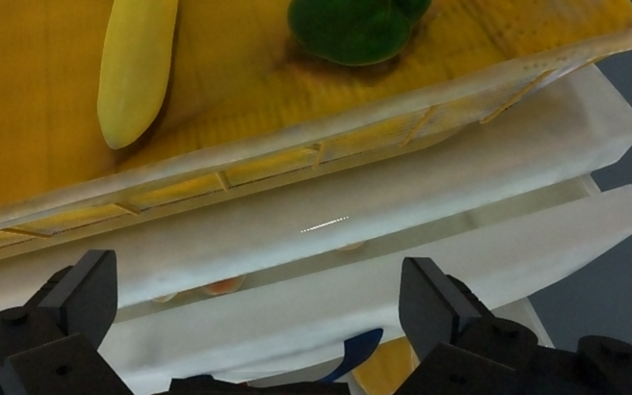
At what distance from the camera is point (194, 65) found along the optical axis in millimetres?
274

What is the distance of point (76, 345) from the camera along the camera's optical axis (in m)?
0.08

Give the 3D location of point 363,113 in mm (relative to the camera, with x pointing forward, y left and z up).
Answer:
(181, -17, 32)

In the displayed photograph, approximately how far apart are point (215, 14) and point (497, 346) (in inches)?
10.21

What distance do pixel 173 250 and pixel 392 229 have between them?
0.369 feet

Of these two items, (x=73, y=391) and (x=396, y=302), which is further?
(x=396, y=302)

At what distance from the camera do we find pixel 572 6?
0.788 feet

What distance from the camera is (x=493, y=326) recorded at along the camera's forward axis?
0.11 m

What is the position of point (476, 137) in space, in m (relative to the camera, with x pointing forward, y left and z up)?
(0.263, -0.082, 0.032)

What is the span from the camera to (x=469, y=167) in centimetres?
25.4

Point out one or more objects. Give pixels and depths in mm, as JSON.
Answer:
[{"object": "yellow banana", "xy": [127, 112], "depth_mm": 227}]

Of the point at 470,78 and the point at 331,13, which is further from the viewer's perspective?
the point at 331,13

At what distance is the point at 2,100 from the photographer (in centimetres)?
26.6

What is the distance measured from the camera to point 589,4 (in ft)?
0.77

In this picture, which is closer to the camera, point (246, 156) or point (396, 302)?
point (246, 156)

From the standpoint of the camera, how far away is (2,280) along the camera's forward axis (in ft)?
0.75

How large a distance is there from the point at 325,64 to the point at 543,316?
1.22m

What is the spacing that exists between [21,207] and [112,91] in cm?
8.3
